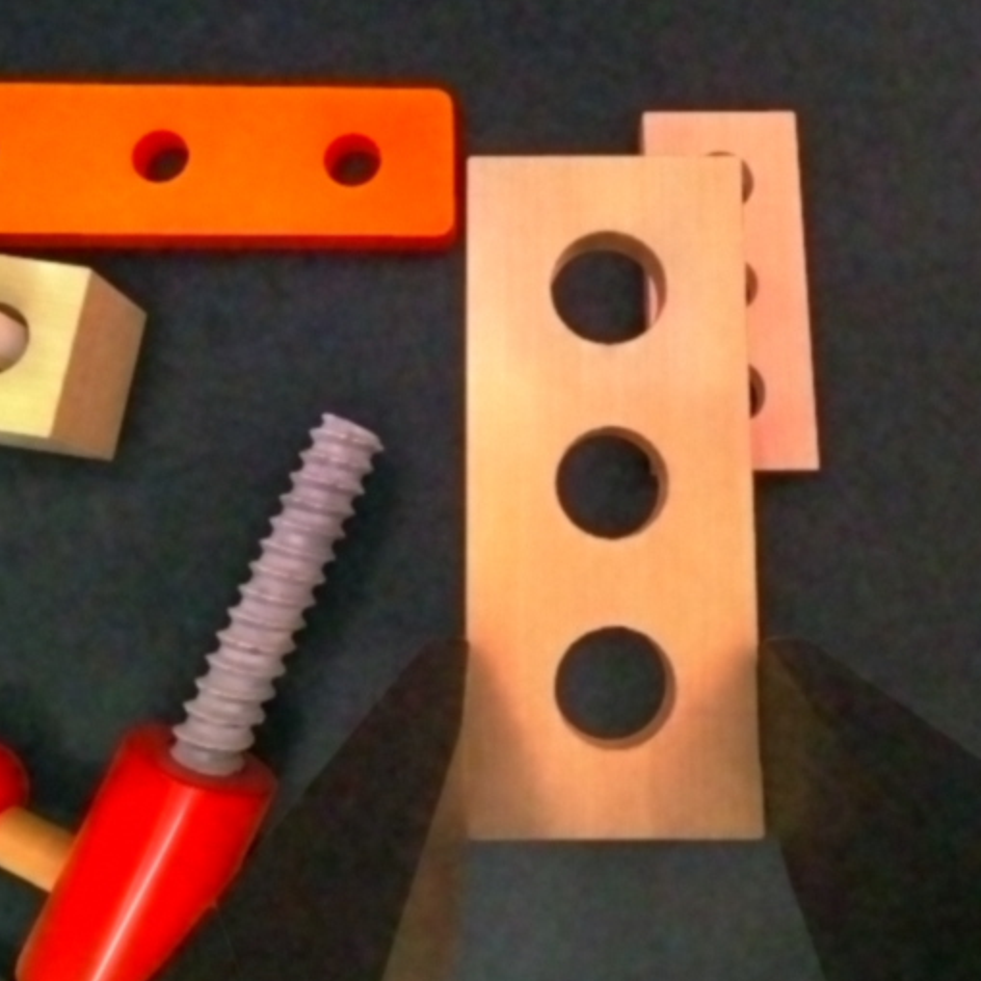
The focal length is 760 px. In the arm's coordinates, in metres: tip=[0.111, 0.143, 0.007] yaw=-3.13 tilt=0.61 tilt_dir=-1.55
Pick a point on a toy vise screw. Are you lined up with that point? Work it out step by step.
Toy vise screw: pixel (145, 862)
Spot straight below the gripper: (553, 645)
Gap right in the picture: about -0.059 m
Gap up in the picture: about -0.028 m
Picture right, in the arm's axes = (cos(yaw), sin(yaw)) = (cos(-3.13), sin(-3.13)) = (-1.000, -0.012)
Picture up, in the arm's axes = (-sin(yaw), cos(yaw)) = (0.012, -1.000)
Move = gap right * picture right + gap up * picture up = -0.059 * (-1.000, -0.012) + (-0.028) * (0.012, -1.000) = (0.059, 0.029) m
Target = tip + move = (0.111, 0.143) + (0.059, 0.029) = (0.170, 0.172) m
Length of the move = sqrt(0.059^2 + 0.029^2) = 0.066 m
Lined up (within 0.02 m)? 0.066 >= 0.02, so no
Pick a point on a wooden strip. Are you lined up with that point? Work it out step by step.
Wooden strip: pixel (62, 176)
Spot straight below the gripper: (553, 645)
Gap right in the picture: about -0.092 m
Gap up in the picture: about 0.087 m
Picture right, in the arm's axes = (cos(yaw), sin(yaw)) = (cos(-3.13), sin(-3.13)) = (-1.000, -0.012)
Picture up, in the arm's axes = (-sin(yaw), cos(yaw)) = (0.012, -1.000)
Move = gap right * picture right + gap up * picture up = -0.092 * (-1.000, -0.012) + 0.087 * (0.012, -1.000) = (0.093, -0.086) m
Target = tip + move = (0.111, 0.143) + (0.093, -0.086) = (0.204, 0.057) m
Length of the move = sqrt(0.093^2 + (-0.086)^2) = 0.127 m
Lined up (within 0.02 m)? 0.127 >= 0.02, so no
